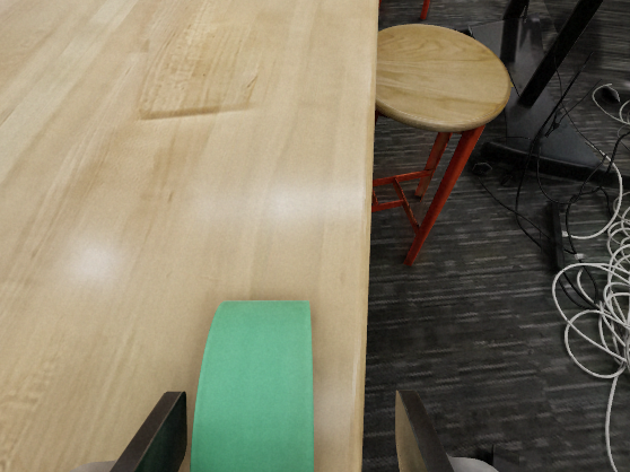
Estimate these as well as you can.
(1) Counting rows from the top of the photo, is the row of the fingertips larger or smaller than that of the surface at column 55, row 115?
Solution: Larger.
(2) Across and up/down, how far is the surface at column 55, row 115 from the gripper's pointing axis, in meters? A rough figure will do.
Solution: 0.16 m left, 0.12 m up.
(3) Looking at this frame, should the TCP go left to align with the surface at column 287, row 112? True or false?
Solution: True.
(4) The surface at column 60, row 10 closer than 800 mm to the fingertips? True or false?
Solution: True.
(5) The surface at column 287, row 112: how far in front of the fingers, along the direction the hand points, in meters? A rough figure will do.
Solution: 0.12 m.
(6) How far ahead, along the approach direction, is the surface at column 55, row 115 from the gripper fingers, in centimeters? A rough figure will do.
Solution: 11 cm.
